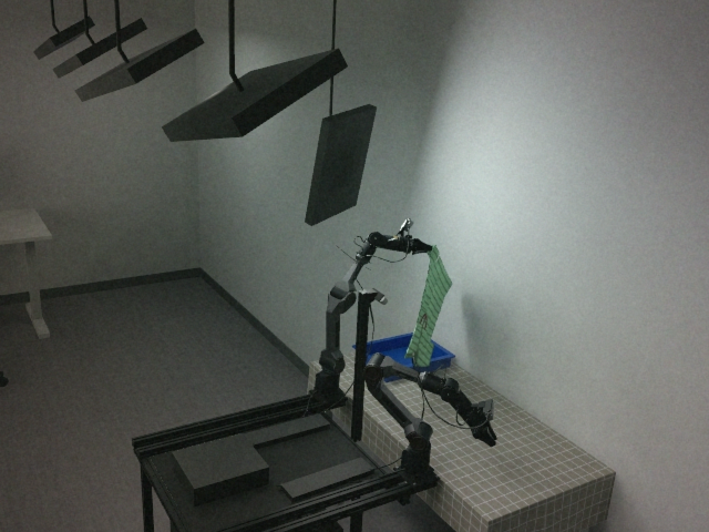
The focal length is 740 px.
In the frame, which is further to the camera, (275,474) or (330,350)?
(330,350)

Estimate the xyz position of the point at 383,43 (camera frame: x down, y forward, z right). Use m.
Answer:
(-1.050, 3.513, 0.139)

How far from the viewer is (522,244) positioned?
2.885m

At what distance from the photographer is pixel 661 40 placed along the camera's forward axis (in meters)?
2.244

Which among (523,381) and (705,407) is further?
(523,381)

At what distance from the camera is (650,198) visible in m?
2.353

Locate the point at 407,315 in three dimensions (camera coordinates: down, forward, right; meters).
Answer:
(0.242, 3.654, 0.259)

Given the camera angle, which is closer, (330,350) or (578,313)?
(578,313)

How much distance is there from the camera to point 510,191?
290.4 cm

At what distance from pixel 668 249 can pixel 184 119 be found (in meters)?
1.556

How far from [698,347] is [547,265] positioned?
0.654 metres

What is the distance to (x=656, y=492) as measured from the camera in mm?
2489

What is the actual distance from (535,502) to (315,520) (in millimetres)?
731

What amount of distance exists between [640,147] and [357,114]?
40.58 inches

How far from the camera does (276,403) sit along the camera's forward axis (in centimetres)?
294.5

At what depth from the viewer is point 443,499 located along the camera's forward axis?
2537mm

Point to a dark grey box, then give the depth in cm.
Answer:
[214,481], 238.3 cm

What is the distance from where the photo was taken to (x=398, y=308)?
3716mm
